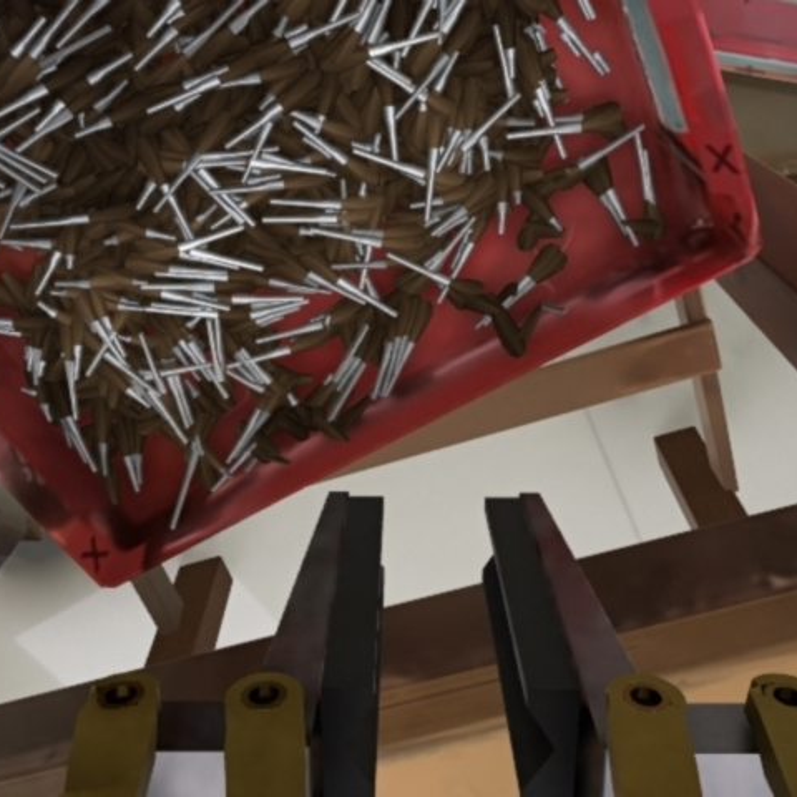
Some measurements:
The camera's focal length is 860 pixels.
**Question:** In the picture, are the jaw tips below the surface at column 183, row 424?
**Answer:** Yes.

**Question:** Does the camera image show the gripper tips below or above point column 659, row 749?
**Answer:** In the camera image, the gripper tips are above point column 659, row 749.

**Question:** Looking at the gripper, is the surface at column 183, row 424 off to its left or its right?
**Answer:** For alignment with the surface at column 183, row 424, the direction of travel is left.

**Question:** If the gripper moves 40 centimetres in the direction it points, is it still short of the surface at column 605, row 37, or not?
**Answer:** No

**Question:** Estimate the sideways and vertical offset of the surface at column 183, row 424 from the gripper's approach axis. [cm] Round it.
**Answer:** To center the surface at column 183, row 424 on the tool axis, the gripper moves 11 centimetres left and 4 centimetres down.

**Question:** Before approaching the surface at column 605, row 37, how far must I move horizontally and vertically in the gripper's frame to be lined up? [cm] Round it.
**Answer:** Aligning the claw with the surface at column 605, row 37 in the gripper's own frame takes 8 centimetres right and 12 centimetres up.

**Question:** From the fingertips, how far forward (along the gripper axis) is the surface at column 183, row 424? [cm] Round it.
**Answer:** Only counting the approach direction, the surface at column 183, row 424 is forward of the fingertip plane by 21 centimetres.

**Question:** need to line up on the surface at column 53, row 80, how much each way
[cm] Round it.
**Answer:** To aim the arm at the surface at column 53, row 80, jog it 14 centimetres left and 10 centimetres up.

